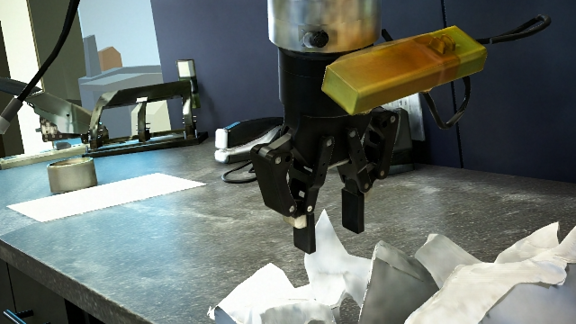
**The white flat paper sheet at x=79, y=197 is how far from the camera?**
1.89 meters.

**How far is the spot at pixel x=280, y=8 from the white flat paper sheet at x=79, y=197?**
1.13 meters.

**How far does the grey tape roll at x=65, y=176 lie from the point of view of this shot?**
1.97 meters.

**How far does the camera sit from the spot at pixel x=210, y=186?**
1.82 meters.

